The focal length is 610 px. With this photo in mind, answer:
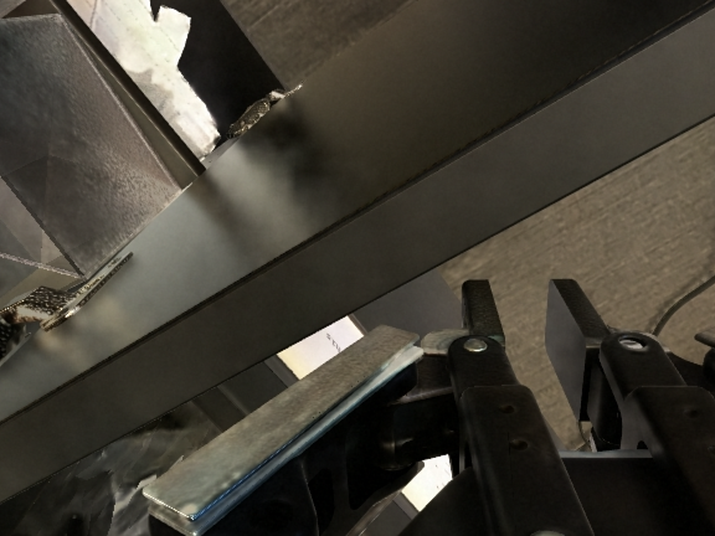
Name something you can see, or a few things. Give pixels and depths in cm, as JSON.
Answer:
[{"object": "open cupboard door", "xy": [236, 289], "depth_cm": 13.3}]

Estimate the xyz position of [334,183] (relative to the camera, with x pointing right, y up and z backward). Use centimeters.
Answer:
(-0.6, 2.2, -15.7)

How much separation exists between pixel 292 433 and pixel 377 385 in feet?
0.071

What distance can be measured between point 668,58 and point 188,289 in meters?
0.117

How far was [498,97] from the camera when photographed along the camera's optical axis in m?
0.131

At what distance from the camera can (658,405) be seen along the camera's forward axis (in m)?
0.095

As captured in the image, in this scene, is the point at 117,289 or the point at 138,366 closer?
the point at 138,366

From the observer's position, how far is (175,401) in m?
0.148

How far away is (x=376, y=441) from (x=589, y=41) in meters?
0.093

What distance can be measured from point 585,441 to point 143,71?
3.177 feet

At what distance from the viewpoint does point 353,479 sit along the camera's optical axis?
0.396ft

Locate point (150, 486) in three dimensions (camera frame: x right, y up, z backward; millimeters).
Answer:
(-28, -30, -84)

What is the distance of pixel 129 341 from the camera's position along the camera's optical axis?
0.476 ft

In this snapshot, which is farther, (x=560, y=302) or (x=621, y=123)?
(x=560, y=302)

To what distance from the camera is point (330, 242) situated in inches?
4.97

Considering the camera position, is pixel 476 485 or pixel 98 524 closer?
pixel 476 485

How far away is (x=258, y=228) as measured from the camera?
6.51 inches

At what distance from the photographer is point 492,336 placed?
5.23 inches
